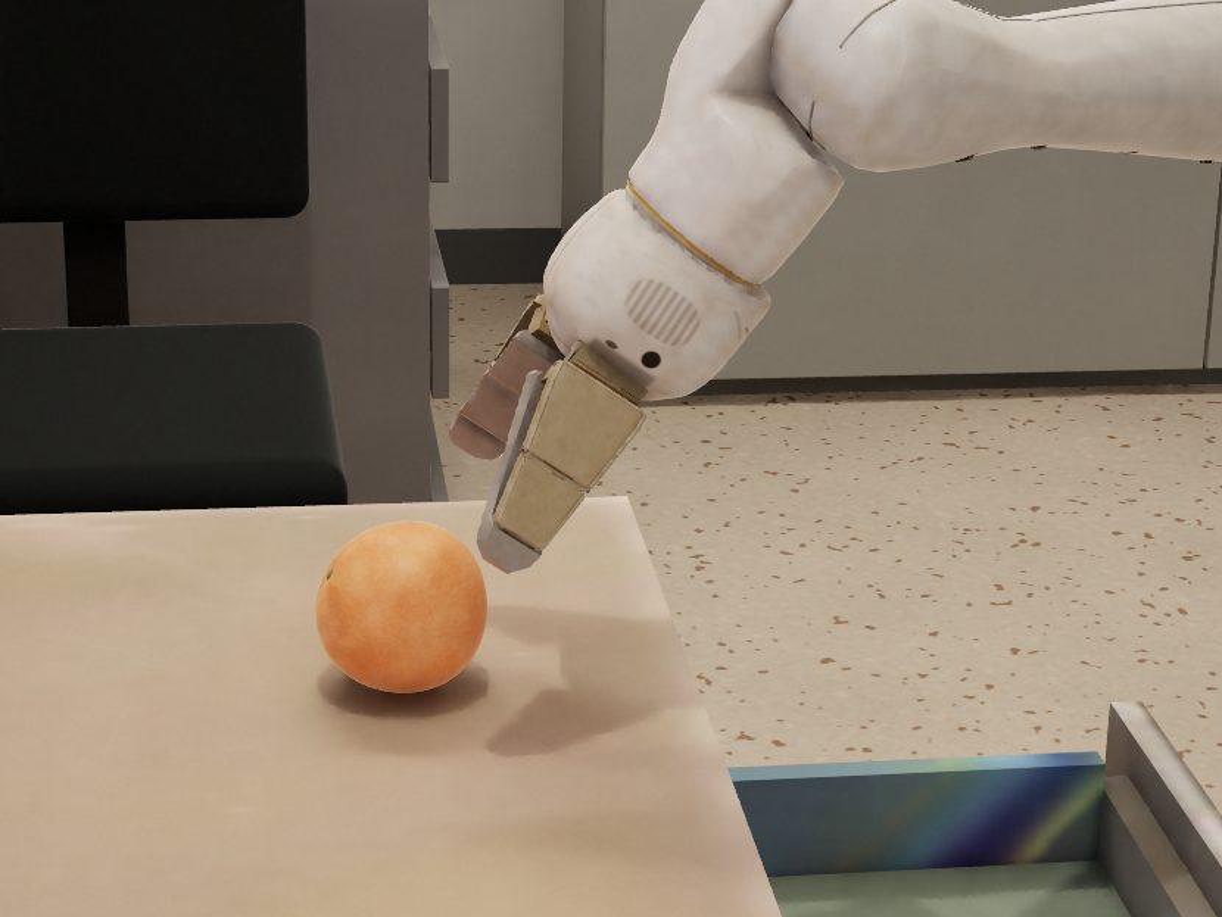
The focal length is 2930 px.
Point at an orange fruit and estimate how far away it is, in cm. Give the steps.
Position in the image: (402, 590)
Edge pixels: (315, 607), (487, 607)
Size in the image = 487 - 315 = 172 px
Real size ≈ 7.8 cm
Distance = focal length * real size / size in the image = 2930 * 7.8 / 172 = 132.9 cm
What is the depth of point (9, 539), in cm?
150.9
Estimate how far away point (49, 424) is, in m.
2.581
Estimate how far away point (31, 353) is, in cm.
275.9
